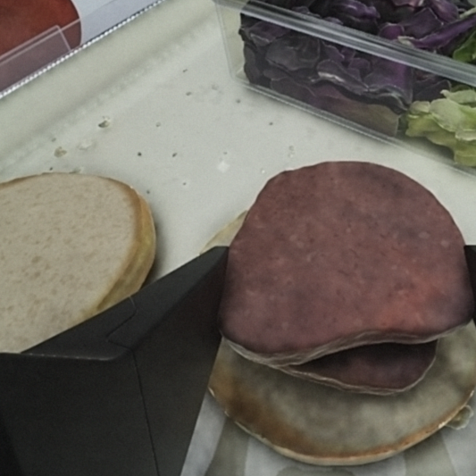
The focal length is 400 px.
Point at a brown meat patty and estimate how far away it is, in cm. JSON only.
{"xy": [337, 287], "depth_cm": 9.6}
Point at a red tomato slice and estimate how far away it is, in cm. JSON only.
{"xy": [7, 12], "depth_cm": 18.4}
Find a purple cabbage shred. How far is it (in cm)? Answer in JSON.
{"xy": [447, 7], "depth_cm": 21.8}
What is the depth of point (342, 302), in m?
0.094
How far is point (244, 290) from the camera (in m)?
0.095
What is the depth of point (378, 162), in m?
0.181
